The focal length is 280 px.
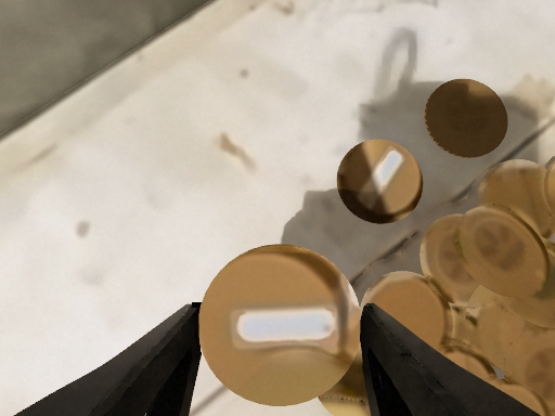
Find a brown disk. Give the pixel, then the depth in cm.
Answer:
[469, 128], 18.5 cm

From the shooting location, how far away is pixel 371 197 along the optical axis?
6.94 inches

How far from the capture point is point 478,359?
15.8 cm

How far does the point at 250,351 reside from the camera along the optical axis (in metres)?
0.094

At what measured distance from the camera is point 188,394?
8.3cm

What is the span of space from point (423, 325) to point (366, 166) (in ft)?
0.327

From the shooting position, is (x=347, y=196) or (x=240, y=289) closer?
(x=240, y=289)

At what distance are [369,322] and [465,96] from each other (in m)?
0.179

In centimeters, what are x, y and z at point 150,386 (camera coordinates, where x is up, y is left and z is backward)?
(-3.8, 2.7, -6.0)

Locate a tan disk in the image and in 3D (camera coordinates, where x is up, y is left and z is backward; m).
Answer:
(501,190), at (0.011, -0.143, -0.179)

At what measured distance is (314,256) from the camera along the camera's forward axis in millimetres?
93

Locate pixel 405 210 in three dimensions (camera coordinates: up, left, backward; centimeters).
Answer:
(-0.2, -8.0, -17.6)

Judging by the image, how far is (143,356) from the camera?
0.063m

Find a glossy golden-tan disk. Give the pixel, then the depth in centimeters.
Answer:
(300, 306), 9.4 centimeters

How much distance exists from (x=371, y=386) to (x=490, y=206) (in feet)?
0.491

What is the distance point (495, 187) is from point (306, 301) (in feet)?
0.531

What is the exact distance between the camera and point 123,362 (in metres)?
0.061

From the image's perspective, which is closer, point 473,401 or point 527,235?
point 473,401

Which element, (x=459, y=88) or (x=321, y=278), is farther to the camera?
(x=459, y=88)

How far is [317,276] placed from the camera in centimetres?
9.4
